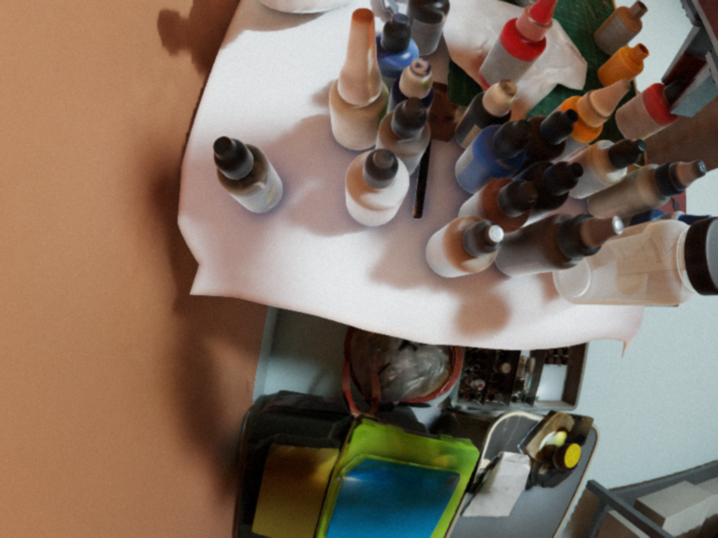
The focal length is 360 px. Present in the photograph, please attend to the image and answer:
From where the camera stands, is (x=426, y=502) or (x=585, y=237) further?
(x=426, y=502)

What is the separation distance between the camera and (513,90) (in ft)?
0.623

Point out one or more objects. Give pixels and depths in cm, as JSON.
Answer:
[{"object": "tall grey-brown bottle", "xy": [521, 255], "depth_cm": 21.4}, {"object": "small grey paint bottle", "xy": [251, 186], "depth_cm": 20.4}]

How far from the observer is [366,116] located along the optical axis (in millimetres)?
211

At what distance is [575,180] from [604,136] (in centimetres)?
15.6

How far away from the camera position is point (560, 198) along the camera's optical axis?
20.3 cm

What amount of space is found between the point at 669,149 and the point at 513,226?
55.6 cm

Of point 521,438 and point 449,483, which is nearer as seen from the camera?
point 449,483

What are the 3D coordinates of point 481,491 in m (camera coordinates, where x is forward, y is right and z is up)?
(0.682, 0.281, -0.513)

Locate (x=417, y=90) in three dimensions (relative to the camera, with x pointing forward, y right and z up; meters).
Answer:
(0.204, 0.037, 0.113)

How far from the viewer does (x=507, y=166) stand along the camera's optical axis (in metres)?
0.206

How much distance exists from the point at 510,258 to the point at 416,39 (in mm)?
191

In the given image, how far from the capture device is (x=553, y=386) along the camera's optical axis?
94.5 centimetres

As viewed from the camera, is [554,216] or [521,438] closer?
[554,216]

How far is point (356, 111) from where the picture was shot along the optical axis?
20.8 cm

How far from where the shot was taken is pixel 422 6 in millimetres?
214

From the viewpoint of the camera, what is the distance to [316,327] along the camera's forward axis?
3.116 ft

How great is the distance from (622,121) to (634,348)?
1108mm
